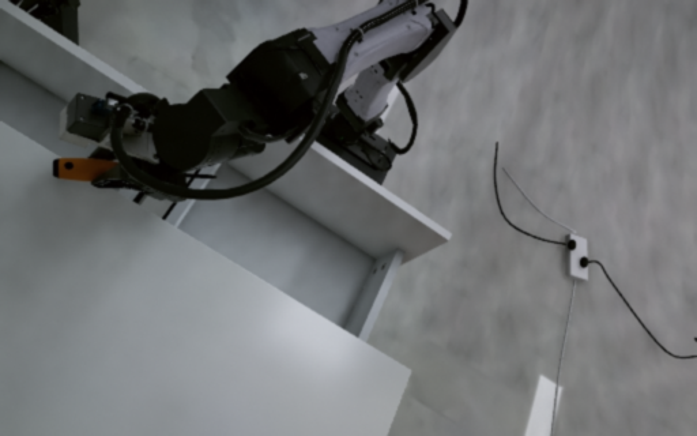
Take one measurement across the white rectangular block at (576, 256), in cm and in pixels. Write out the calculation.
True size ≈ 15.9 cm
Opposite edges: (576, 236), (576, 279)
Size in pixels = 279 - 236 = 43 px
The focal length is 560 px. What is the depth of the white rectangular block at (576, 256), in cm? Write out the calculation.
Distance from the camera = focal length × true size / size in pixels = 560 × 15.9 / 43 = 207.1 cm
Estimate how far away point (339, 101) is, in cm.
96.7
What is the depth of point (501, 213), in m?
1.91
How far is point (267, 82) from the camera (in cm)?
52.3
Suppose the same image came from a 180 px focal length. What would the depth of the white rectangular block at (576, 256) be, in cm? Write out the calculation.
Distance from the camera = focal length × true size / size in pixels = 180 × 15.9 / 43 = 66.6 cm
